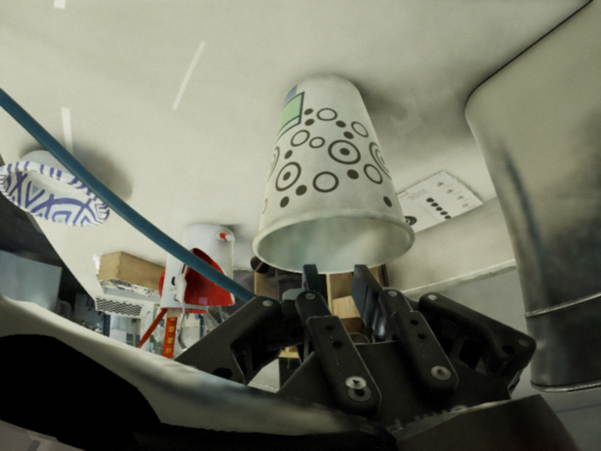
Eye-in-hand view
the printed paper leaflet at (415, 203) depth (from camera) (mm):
348
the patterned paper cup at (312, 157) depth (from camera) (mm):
135
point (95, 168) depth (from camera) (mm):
252
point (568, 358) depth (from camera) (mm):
92
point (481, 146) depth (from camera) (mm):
180
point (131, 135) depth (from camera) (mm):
216
